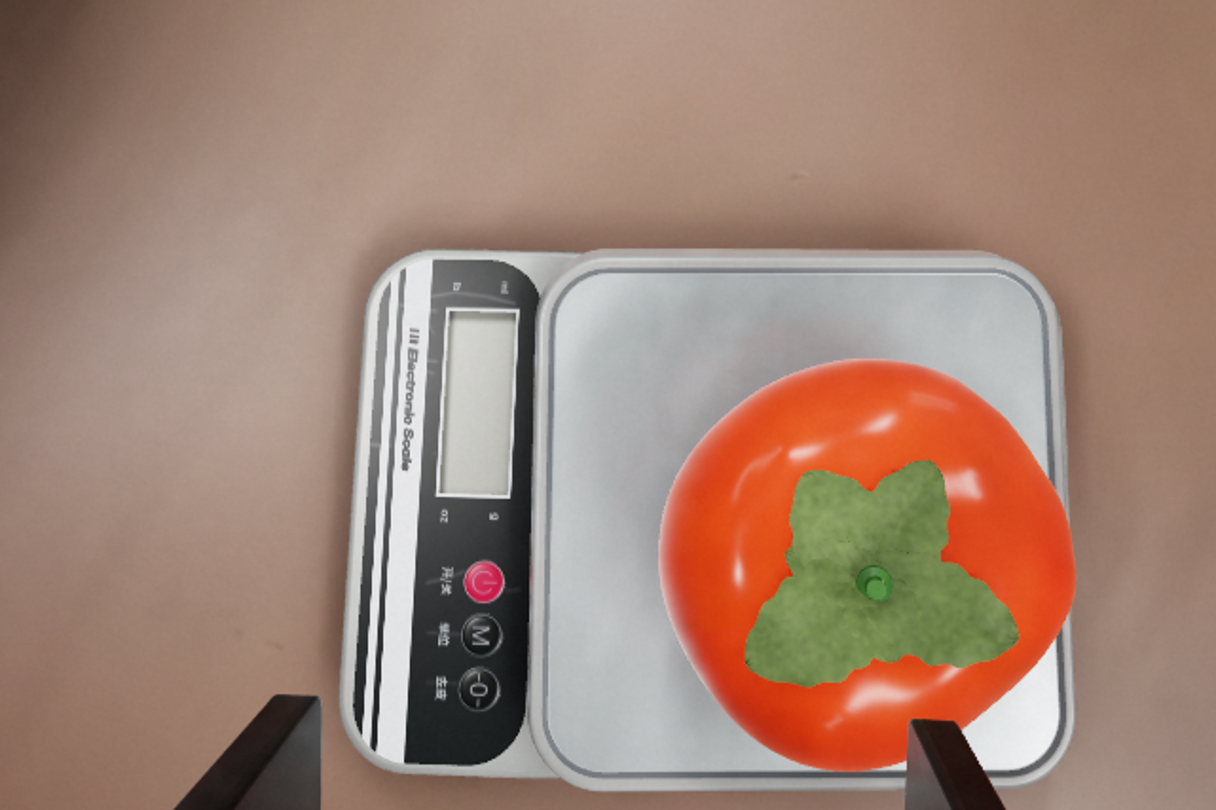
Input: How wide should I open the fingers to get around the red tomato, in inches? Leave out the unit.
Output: 3.3
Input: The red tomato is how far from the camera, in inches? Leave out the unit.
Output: 7.2
